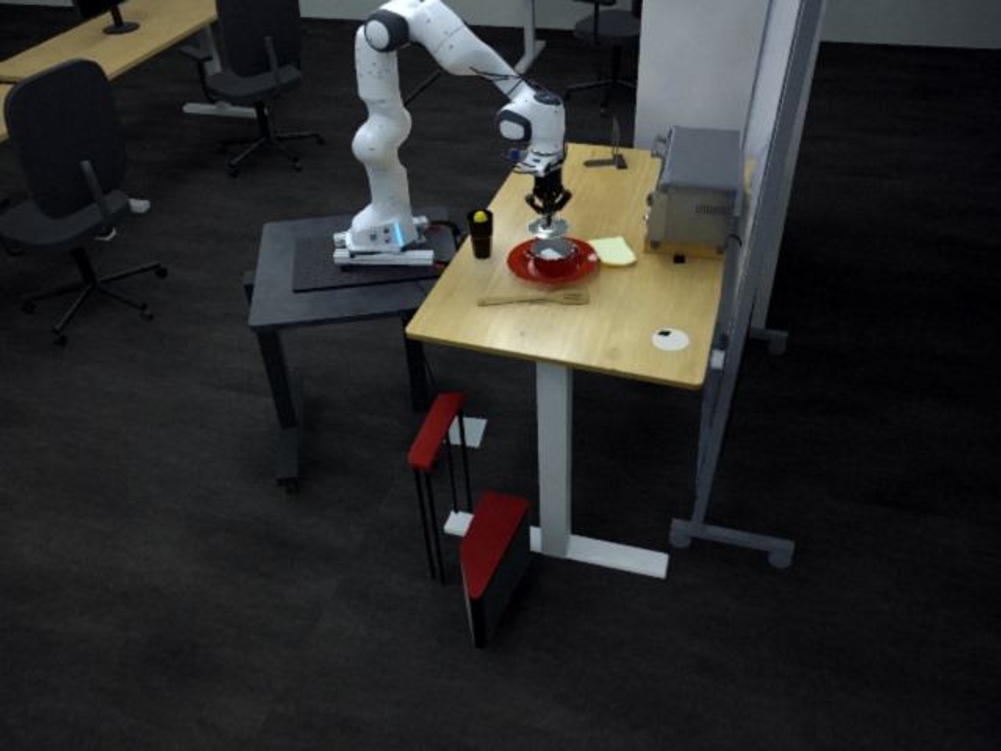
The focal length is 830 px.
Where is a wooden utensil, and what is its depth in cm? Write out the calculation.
Location: (576, 298)
Opposite edges: (483, 298), (589, 297)
Size in the image = sqrt((589 - 483)^2 + (298 - 297)^2) = 106 px
Real size ≈ 28.4 cm
Distance from the camera = focal length * real size / size in the image = 830 * 28.4 / 106 = 222.4 cm
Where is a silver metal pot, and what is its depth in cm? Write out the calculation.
Location: (559, 244)
Opposite edges: (531, 255), (575, 255)
Size in the image = 575 - 531 = 44 px
Real size ≈ 12.1 cm
Distance from the camera = focal length * real size / size in the image = 830 * 12.1 / 44 = 228.2 cm
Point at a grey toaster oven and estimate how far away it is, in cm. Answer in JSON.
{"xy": [717, 183], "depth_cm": 216.0}
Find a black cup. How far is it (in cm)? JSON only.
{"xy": [485, 227], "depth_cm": 231.7}
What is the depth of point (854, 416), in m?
3.012
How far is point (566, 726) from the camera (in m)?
2.165
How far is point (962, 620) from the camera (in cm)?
235.1
